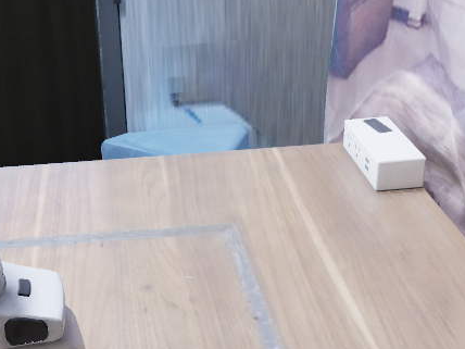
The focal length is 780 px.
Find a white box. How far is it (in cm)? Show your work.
Pixel: (373, 142)
Opposite edges: (360, 170), (407, 137)
Span in the image = √((407 - 360)² + (170 - 137)²) = 57 px
Physical span ≈ 7.8 cm
Depth = focal length · physical span / span in the image = 780 · 7.8 / 57 = 106.7 cm
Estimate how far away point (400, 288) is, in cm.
84.7
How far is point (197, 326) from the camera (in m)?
0.810
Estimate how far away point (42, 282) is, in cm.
61.1
